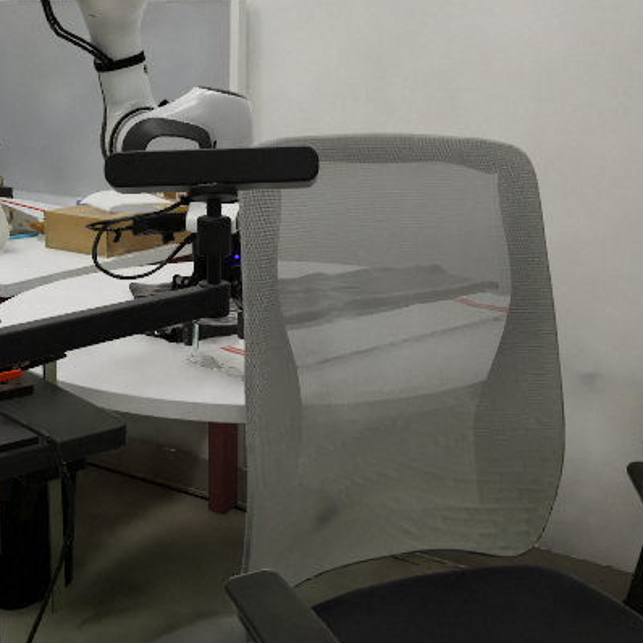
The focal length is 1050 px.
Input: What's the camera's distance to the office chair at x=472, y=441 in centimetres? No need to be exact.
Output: 140
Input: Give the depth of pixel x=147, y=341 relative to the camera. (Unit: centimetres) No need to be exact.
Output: 159
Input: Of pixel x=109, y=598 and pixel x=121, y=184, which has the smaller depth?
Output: pixel x=121, y=184
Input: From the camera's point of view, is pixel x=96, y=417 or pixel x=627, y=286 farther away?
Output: pixel x=627, y=286
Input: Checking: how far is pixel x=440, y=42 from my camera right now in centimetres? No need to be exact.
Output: 224
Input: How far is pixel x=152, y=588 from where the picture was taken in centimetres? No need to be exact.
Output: 235
